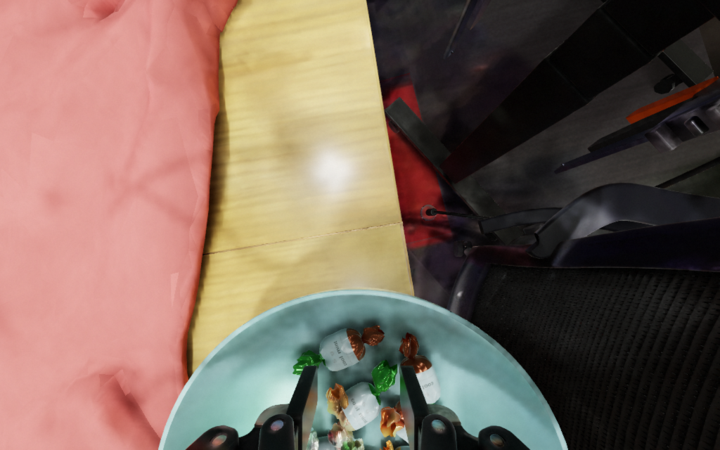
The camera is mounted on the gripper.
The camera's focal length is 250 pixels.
<question>Does pixel (60, 434) appear on the left or right relative to the tool tip? Tell me briefly.</question>
<answer>To center on pixel (60, 434), the arm must translate left.</answer>
<question>Does the mint at (339, 344) appear on the left or right relative to the tool tip? Tell me briefly.</question>
<answer>To center on the mint at (339, 344), the arm must translate left.</answer>
<question>Does pixel (383, 138) appear on the left or right relative to the tool tip? Tell me briefly.</question>
<answer>To center on pixel (383, 138), the arm must translate right.</answer>
<question>Does pixel (570, 418) appear on the left or right relative to the tool tip? Tell me briefly.</question>
<answer>To center on pixel (570, 418), the arm must translate right.</answer>
